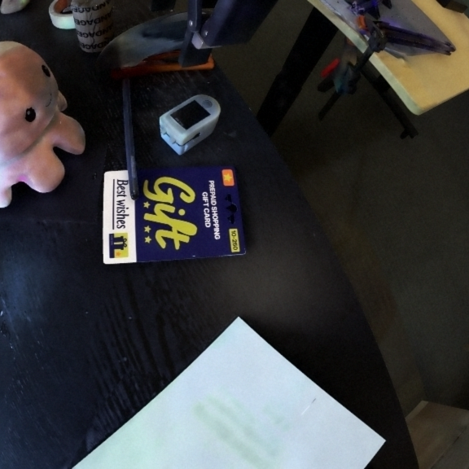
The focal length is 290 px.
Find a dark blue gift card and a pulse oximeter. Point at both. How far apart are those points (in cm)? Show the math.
Dark blue gift card: pixel (164, 203), depth ≈ 26.9 cm
Pulse oximeter: pixel (190, 124), depth ≈ 25.8 cm
Offset in the image plane ≈ 8.0 cm
Depth offset = 26.9 − 25.8 = 1.1 cm
Distance = √(offset in the image plane² + depth offset²) = √(8.0² + 1.1²) = 8.1 cm
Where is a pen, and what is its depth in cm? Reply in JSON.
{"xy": [126, 80], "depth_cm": 29.0}
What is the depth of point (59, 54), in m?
0.296
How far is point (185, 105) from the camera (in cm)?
26.2
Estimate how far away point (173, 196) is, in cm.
27.3
